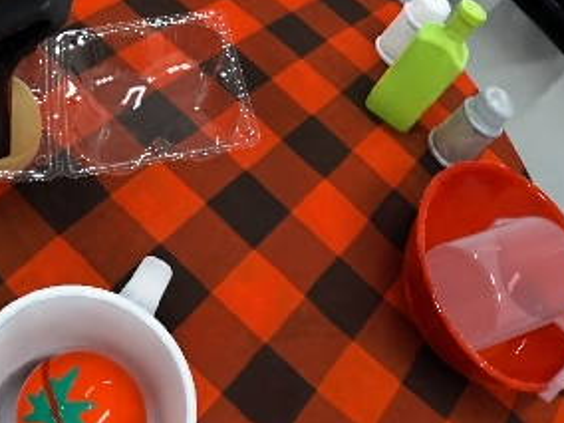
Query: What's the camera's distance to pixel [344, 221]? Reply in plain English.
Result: 39.0cm, roughly.
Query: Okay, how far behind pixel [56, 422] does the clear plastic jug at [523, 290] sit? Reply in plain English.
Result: The clear plastic jug at [523, 290] is 10.5cm farther back.
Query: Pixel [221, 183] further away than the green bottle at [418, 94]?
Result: no
